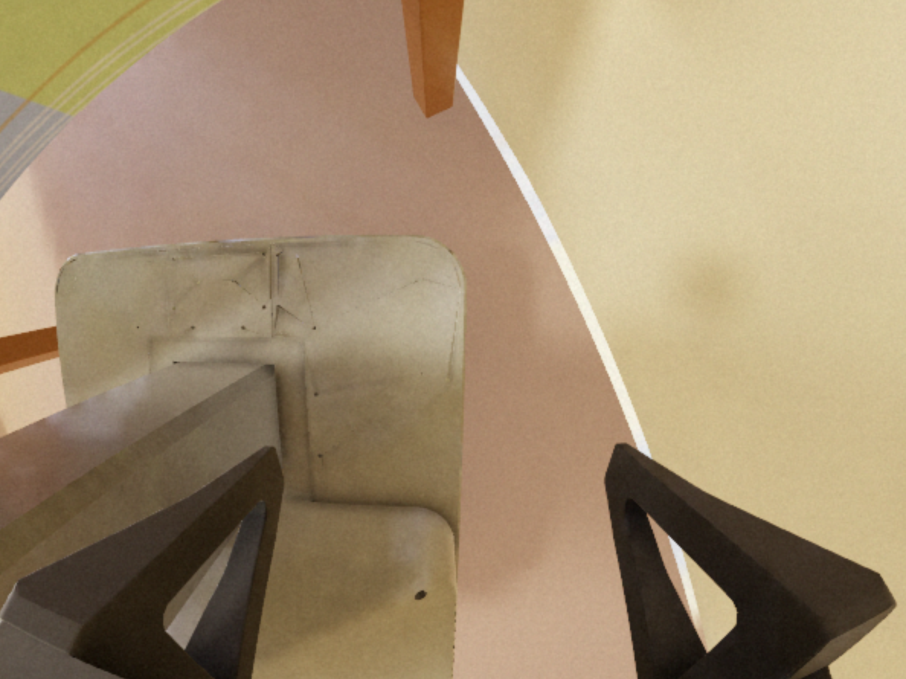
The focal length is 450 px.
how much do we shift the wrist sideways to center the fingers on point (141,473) left by 0.16 meters
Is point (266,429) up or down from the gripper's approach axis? down
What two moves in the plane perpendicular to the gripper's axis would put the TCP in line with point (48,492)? left by 0.18 meters, then down by 0.04 meters
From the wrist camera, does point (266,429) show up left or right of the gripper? left
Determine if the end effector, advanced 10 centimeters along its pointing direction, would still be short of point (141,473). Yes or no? no
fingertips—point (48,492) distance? 0.18 meters
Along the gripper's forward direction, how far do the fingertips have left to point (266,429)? 0.23 meters
